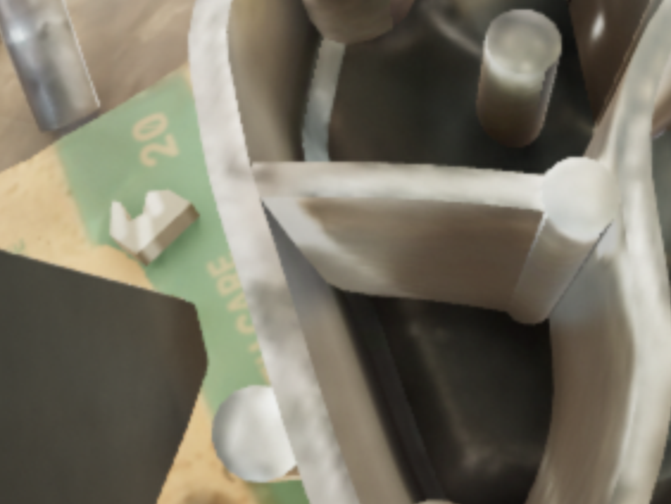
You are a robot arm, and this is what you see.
**What's farther from the viewpoint: point column 477, row 357 or point column 72, row 77?
[A] point column 72, row 77
[B] point column 477, row 357**
A

**What's farther from the viewpoint: point column 208, row 398 or point column 93, row 260?
[A] point column 93, row 260
[B] point column 208, row 398**
A

**What's farther from the viewpoint: point column 222, row 255 or point column 496, row 481?
[A] point column 496, row 481
[B] point column 222, row 255**
B

**Where along the depth axis is point column 274, row 5, counting from the camera?
[A] 25.0 cm
[B] 5.5 cm
[C] 11.7 cm**
C

**Next, the distance between point column 274, row 5 and point column 496, row 481.
[A] 4.3 cm
[B] 2.0 cm
[C] 9.2 cm**
C

**What's the spatial distance between point column 477, row 357 and point column 208, row 398?
[A] 26.4 cm
[B] 6.9 cm
[C] 13.5 cm**
C

